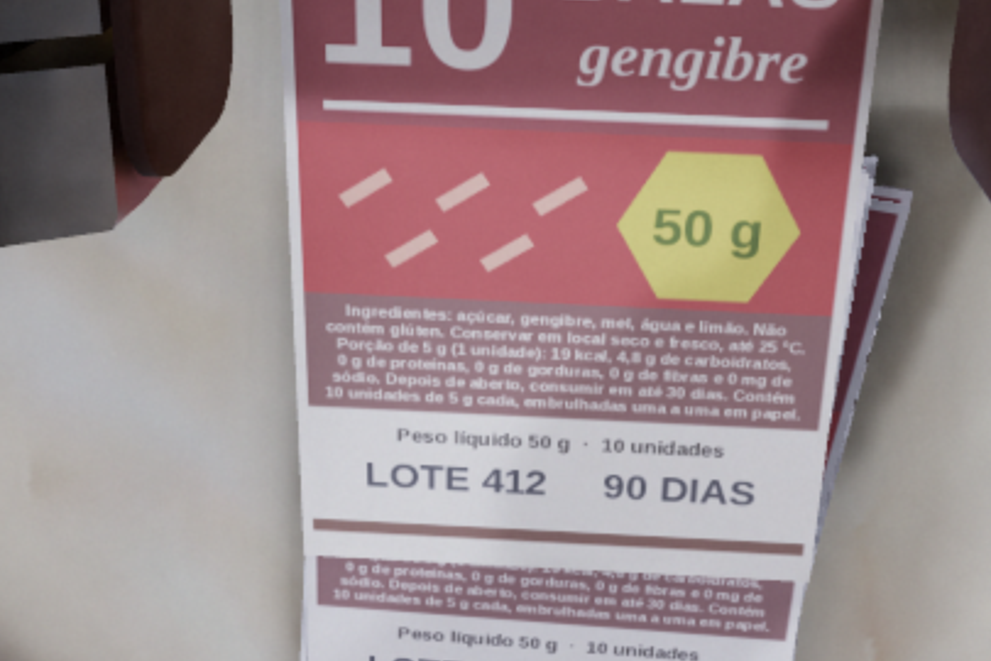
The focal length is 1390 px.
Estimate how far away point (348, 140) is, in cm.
16.3
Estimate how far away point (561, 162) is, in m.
0.162
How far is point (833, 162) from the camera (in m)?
0.161
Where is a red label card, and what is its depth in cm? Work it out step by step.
Pixel: (466, 45)
Endpoints: (288, 208), (853, 228)
Size in the image = √((853 − 288)² + (228 − 208)²) = 565 px
True size ≈ 6.7 cm
Depth = focal length × true size / size in the image = 1390 × 6.7 / 565 = 16.5 cm
